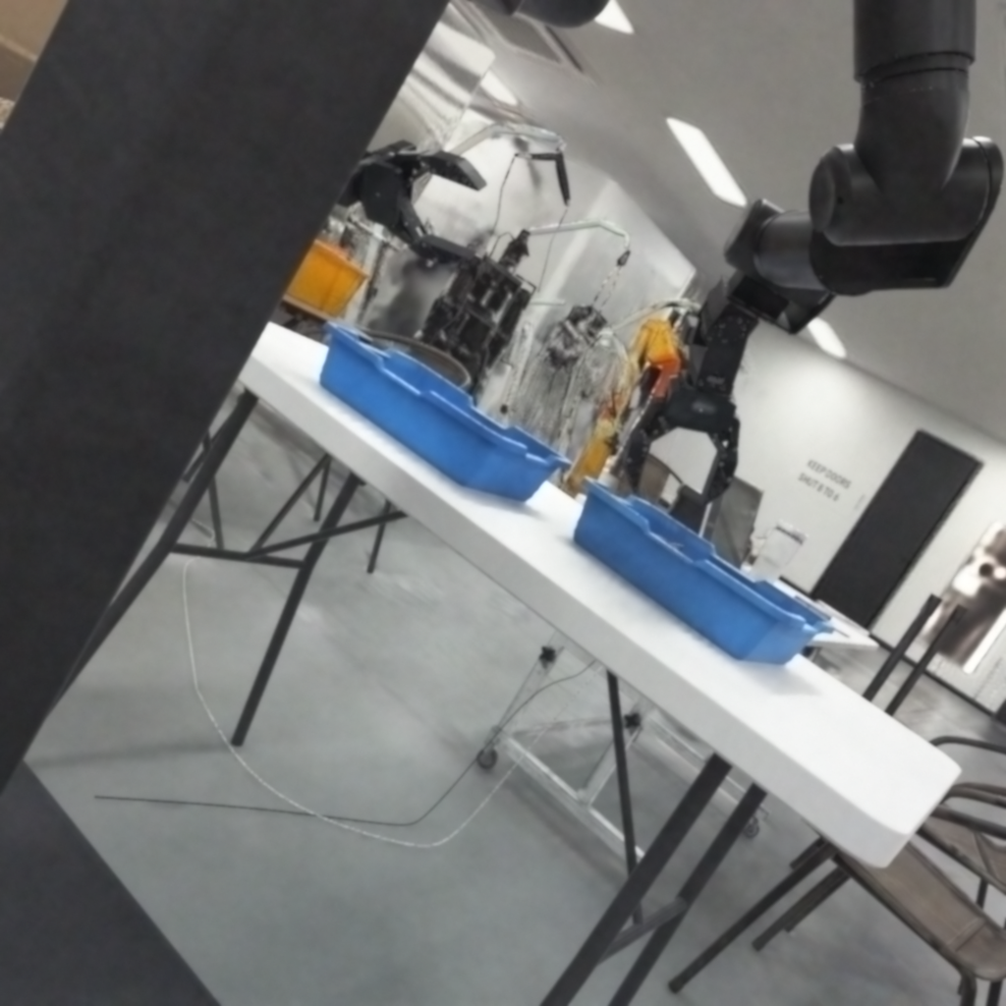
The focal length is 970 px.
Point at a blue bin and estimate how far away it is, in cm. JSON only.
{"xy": [423, 414], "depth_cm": 117.0}
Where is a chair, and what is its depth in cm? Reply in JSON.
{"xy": [951, 926], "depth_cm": 187.2}
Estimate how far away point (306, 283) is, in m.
2.42
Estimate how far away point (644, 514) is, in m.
1.38
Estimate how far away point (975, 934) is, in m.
1.90
